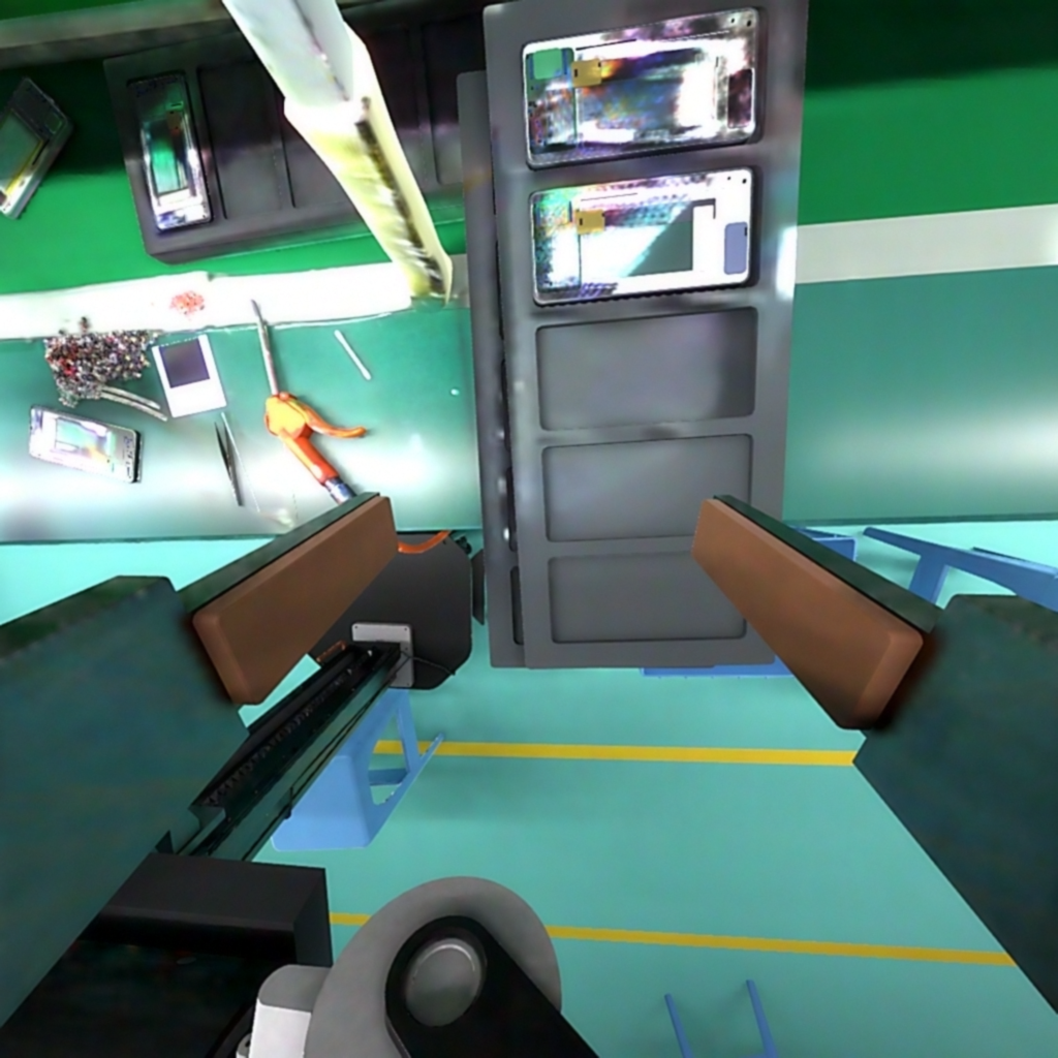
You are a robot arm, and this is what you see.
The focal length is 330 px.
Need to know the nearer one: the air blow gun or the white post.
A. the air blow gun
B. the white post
B
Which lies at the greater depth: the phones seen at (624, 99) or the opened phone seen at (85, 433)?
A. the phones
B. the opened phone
B
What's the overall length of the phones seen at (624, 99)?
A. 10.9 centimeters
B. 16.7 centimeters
B
